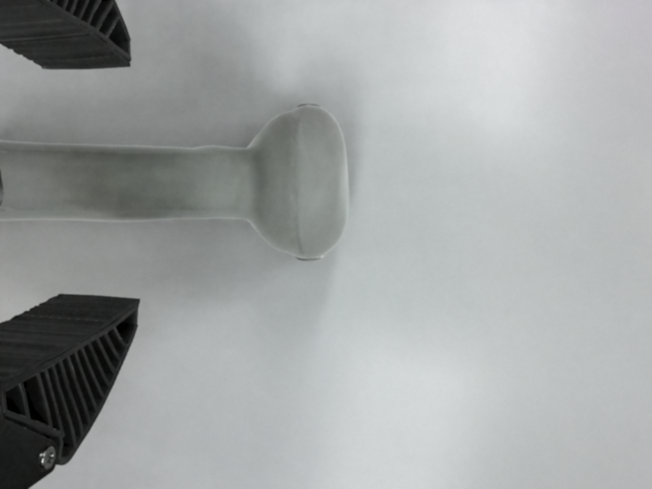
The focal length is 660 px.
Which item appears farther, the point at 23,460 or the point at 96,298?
the point at 96,298

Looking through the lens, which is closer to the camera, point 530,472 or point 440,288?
point 440,288

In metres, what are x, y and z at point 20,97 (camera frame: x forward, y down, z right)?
(0.278, -0.062, -0.129)

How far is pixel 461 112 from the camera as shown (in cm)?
37.5

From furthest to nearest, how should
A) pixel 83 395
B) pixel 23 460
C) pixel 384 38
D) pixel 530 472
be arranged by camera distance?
1. pixel 530 472
2. pixel 384 38
3. pixel 83 395
4. pixel 23 460

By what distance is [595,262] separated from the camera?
0.428m

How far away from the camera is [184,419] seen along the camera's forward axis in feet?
1.047

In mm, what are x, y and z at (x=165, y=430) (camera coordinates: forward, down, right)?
(316, 89, -77)

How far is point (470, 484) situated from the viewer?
39.8 cm

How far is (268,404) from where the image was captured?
0.337 meters

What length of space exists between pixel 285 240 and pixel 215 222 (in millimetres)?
73

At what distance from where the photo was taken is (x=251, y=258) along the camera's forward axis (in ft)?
1.074

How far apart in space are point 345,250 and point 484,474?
0.559 feet

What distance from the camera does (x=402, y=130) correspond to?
0.359 meters

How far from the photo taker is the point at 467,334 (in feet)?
1.274

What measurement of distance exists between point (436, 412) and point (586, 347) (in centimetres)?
12.1

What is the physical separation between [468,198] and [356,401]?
0.132 meters
